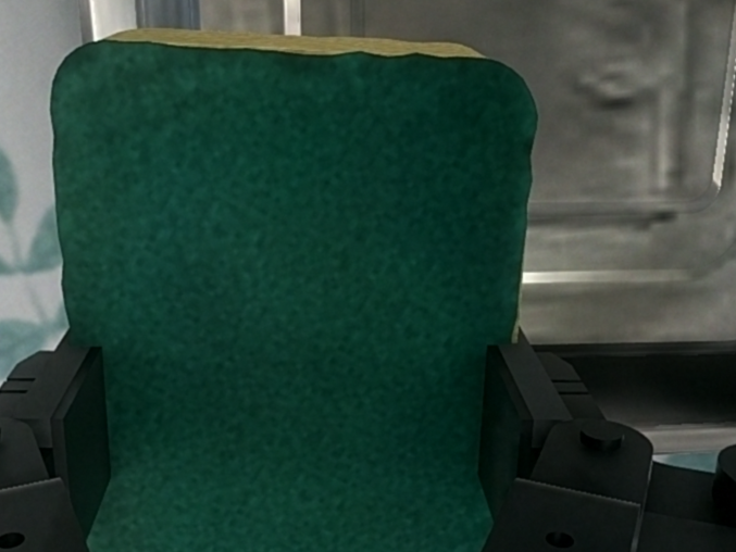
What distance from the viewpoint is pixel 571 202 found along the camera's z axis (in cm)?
22.7

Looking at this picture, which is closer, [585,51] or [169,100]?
[169,100]

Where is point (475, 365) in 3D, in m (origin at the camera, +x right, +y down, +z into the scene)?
(0.016, 0.014, 0.144)

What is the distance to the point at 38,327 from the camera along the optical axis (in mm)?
231

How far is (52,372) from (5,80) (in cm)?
10.7

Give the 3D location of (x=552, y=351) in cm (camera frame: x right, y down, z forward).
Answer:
(4.6, 1.9, 23.8)

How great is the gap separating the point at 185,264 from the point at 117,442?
0.031m

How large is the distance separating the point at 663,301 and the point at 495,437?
0.376 ft

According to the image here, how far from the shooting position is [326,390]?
0.471ft

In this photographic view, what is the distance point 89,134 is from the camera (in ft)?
0.422

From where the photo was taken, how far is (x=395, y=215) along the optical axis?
0.445ft

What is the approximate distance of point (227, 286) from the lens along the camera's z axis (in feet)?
0.450

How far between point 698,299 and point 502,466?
124 mm

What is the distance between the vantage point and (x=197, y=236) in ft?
0.441

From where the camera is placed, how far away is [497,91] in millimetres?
131

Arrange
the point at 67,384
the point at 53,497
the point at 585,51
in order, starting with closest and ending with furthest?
the point at 53,497 → the point at 67,384 → the point at 585,51

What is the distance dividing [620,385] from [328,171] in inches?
5.01

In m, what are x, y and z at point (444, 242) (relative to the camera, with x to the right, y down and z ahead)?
(0.011, -0.005, 0.138)

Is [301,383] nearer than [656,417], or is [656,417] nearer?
[301,383]

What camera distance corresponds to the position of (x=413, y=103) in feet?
0.429

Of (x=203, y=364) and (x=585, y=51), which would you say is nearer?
(x=203, y=364)

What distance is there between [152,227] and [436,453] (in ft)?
0.183

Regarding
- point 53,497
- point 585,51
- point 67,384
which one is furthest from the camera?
point 585,51
